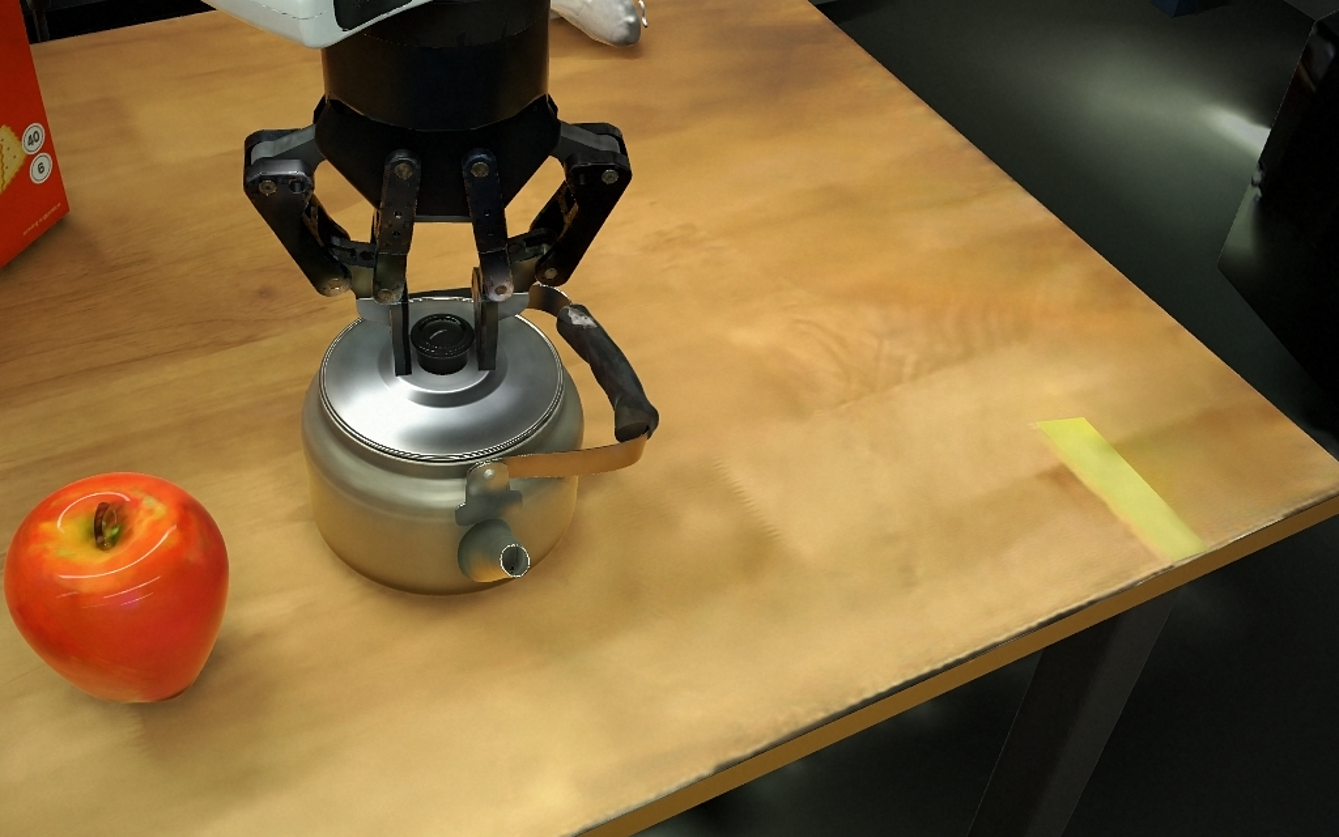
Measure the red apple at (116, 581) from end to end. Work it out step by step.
Real span ≈ 8.3 cm
Edges: (116, 472), (116, 702)
Span in the image = 702 − 472 = 230 px
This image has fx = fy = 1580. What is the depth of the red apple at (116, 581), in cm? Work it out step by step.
Distance from the camera = focal length × real span / span in the image = 1580 × 8.3 / 230 = 57.0 cm
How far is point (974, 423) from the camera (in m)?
0.745
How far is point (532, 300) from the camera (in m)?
0.695
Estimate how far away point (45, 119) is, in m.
0.752
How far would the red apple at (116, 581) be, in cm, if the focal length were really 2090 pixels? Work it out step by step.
Distance from the camera = focal length × real span / span in the image = 2090 × 8.3 / 230 = 75.4 cm
